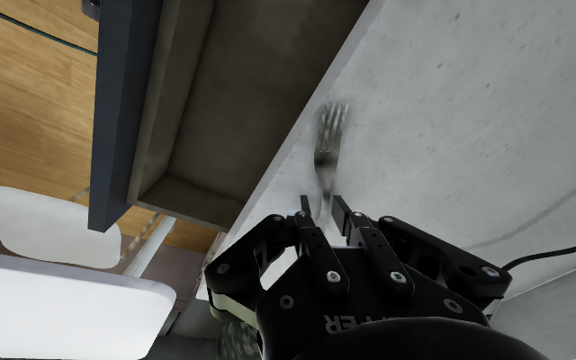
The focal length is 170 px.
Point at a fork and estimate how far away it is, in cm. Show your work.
Position in the image: (322, 170)
Endpoints: (314, 164), (336, 168)
Size in pixels = √((336 − 314)² + (168 − 164)²) = 22 px
Physical size ≈ 2.2 cm
Distance from the camera = focal length × physical size ÷ size in pixels = 170 × 2.2 ÷ 22 = 17.0 cm
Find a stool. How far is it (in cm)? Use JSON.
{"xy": [43, 233], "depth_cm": 63.4}
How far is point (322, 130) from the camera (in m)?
0.141
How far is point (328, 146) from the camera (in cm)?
14.8
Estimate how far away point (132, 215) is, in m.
1.291
